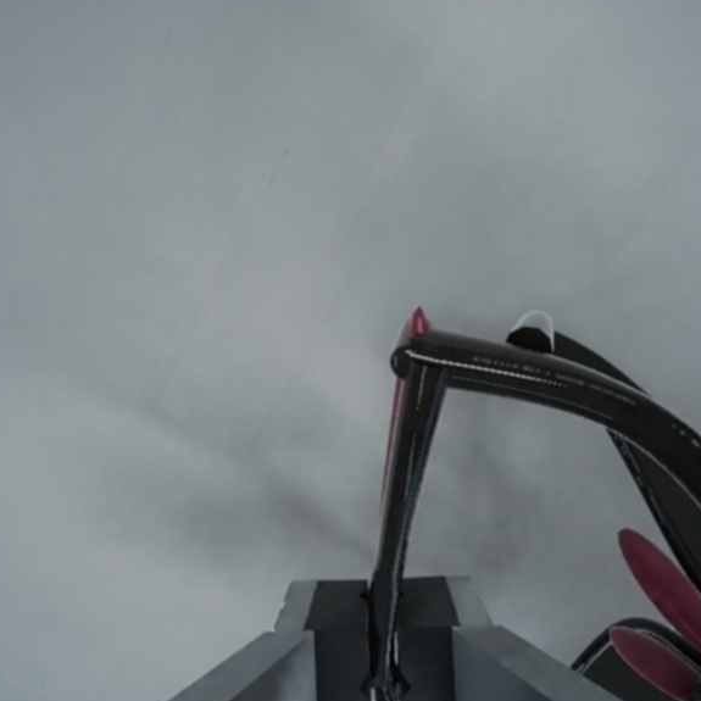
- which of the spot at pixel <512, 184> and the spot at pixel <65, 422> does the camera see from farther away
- The spot at pixel <65, 422>.
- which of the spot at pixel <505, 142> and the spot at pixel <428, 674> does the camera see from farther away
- The spot at pixel <505, 142>.
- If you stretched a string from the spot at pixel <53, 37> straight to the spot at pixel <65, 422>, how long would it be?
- About 0.092 m.
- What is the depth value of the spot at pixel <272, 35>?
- About 0.087 m.
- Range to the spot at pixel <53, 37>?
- About 0.088 m.
